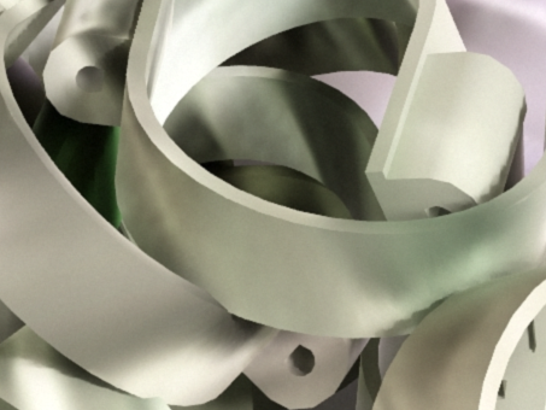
1. Distance of the spot at pixel (80,145) from the lens?
Roughly 485 millimetres
2. Quick one: depth of the spot at pixel (377,378)?
Roughly 506 millimetres
3. Please tell me the depth of the spot at pixel (251,361) as seen from the camera.
Roughly 477 millimetres
4. What's the depth to the spot at pixel (221,279)?
Roughly 449 millimetres
5. What's the z-distance of the spot at pixel (218,239) from the camera?
Roughly 444 millimetres
